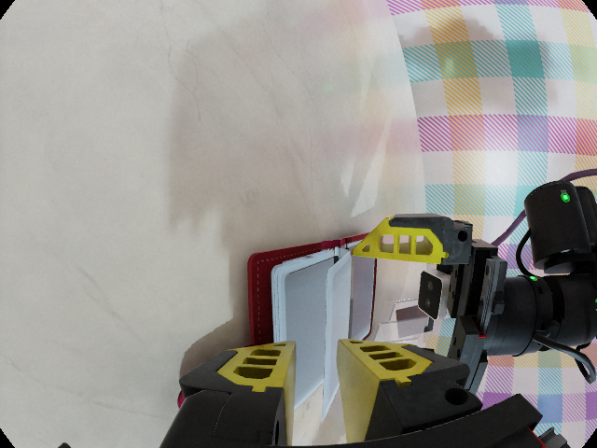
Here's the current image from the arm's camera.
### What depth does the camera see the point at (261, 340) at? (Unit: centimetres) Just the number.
10.9

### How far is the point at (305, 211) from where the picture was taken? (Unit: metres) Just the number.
0.141

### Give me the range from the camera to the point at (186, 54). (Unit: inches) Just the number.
2.9

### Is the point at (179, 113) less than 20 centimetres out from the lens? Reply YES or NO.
YES

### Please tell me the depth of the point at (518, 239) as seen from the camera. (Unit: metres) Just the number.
0.497

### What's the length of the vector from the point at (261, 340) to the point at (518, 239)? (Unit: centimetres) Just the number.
73.3

